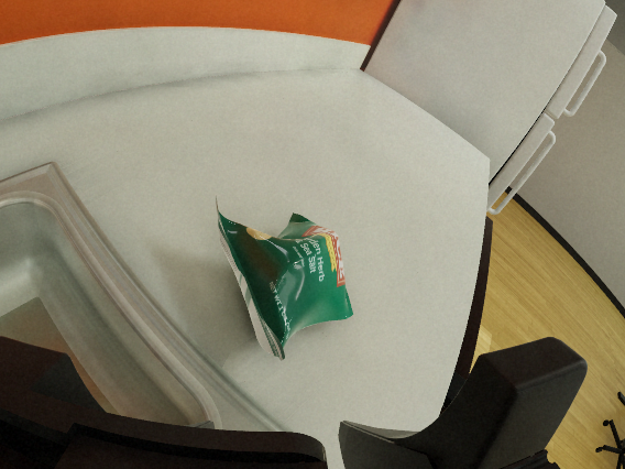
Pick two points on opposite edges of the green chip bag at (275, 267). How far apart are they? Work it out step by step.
Real span ≈ 8.8 cm
Edge pixels: (238, 282), (338, 243)
Apparent span = √((338 - 238)² + (282 - 243)²) = 107 px
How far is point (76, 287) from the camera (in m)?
0.300
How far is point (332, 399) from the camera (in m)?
0.236
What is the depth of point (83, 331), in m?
0.289
